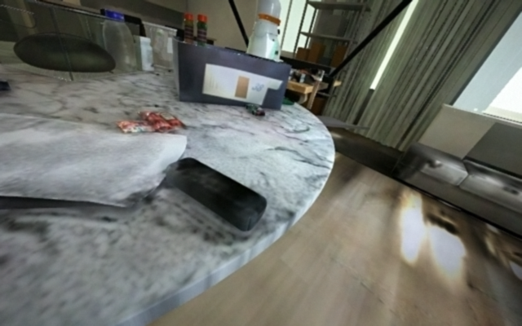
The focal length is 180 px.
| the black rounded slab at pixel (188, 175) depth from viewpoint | 0.173 m |
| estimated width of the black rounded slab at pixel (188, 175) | 0.036 m |
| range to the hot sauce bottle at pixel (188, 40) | 0.535 m |
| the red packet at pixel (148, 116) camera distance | 0.288 m |
